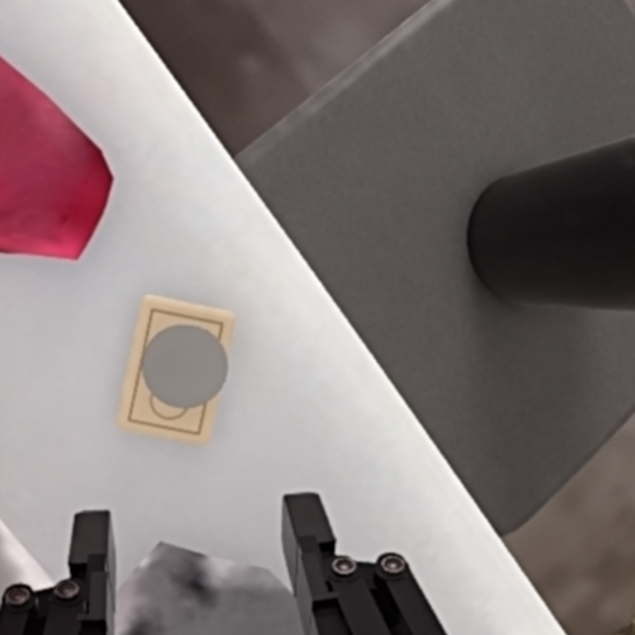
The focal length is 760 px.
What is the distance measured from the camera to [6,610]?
0.446 ft

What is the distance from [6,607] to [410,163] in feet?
2.049

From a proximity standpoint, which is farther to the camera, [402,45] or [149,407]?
[402,45]

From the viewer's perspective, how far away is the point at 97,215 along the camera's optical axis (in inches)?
7.72

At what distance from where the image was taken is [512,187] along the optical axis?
0.653 metres

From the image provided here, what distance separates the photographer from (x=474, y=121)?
72.1 cm

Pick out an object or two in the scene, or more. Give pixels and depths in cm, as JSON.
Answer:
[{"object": "grey disc", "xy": [181, 382], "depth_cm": 20.2}, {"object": "beige rectangular slip", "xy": [149, 321], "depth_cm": 20.1}]

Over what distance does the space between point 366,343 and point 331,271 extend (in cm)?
7.5

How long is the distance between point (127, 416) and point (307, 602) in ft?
0.256

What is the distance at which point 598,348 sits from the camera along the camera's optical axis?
76.2 cm

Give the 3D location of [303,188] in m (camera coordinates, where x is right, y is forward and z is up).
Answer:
(-0.013, 0.689, 0.117)

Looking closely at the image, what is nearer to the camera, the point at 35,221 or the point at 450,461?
the point at 35,221

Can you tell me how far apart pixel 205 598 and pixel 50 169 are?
0.127m

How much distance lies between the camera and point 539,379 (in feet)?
2.459

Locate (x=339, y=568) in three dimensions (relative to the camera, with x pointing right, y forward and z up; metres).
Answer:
(0.006, 0.152, -0.051)

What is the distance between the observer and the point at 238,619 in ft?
0.695

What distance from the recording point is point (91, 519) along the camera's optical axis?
164mm
